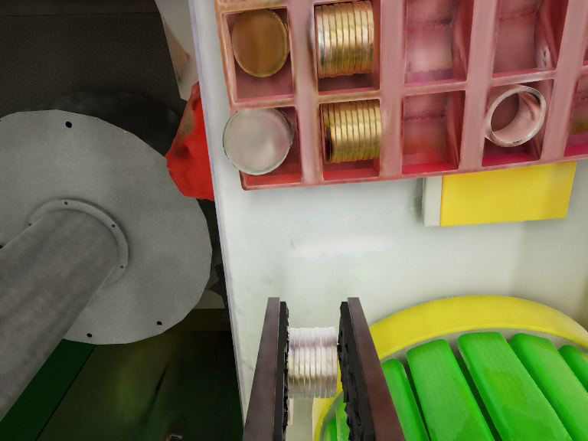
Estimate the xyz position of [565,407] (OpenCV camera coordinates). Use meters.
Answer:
(0.095, 0.066, 0.145)

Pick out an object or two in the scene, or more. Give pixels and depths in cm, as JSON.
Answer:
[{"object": "yellow round holder", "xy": [513, 314], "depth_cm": 18.2}, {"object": "green lighter", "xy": [430, 360], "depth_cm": 17.3}]

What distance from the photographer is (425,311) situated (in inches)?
7.55

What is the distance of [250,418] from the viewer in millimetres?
97

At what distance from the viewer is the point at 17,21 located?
2.845ft

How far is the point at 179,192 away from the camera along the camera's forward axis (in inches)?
29.53

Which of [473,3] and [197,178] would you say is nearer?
[473,3]

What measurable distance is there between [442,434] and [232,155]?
121mm

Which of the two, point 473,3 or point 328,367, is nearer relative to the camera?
point 473,3

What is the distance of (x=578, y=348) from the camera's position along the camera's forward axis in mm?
182

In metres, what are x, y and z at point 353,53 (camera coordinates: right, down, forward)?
(0.017, -0.049, 0.121)

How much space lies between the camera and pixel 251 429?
0.094m

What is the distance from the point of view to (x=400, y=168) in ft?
0.456

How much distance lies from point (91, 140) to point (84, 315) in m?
0.389

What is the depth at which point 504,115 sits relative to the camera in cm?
14.8

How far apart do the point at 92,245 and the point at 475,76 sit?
71.3 cm

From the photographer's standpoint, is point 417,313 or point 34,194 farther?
point 34,194

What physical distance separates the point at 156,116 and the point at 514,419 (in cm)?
81.6
